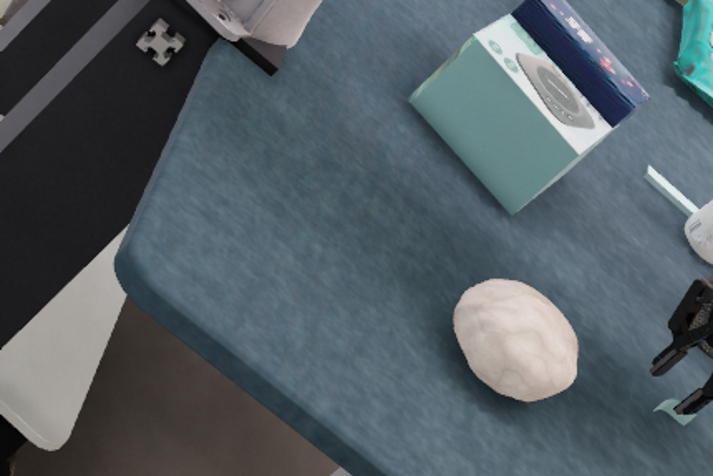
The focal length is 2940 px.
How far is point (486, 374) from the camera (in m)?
2.678
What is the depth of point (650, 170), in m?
3.265
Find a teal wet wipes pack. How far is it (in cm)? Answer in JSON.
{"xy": [703, 37], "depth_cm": 350.8}
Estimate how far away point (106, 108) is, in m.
2.832
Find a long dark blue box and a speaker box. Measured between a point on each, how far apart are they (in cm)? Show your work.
Long dark blue box: pixel (601, 88), depth ≈ 301.3 cm
Speaker box: pixel (493, 75), depth ≈ 292.9 cm
Gap in the image plane ≈ 10.7 cm
Depth gap = 301.3 − 292.9 = 8.4 cm
Straight-line distance = √(gap in the image plane² + depth gap²) = √(10.7² + 8.4²) = 13.6 cm
